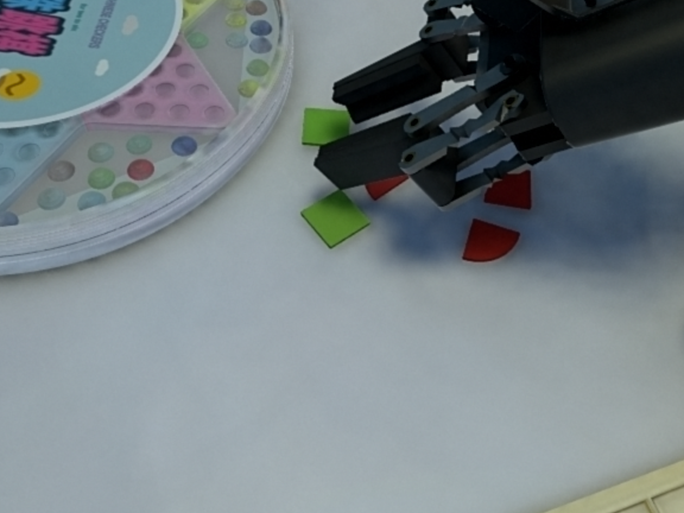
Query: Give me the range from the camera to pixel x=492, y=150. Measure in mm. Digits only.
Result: 299
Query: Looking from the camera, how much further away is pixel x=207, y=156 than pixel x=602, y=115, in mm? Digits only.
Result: 96
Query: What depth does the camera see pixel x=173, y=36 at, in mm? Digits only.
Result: 378
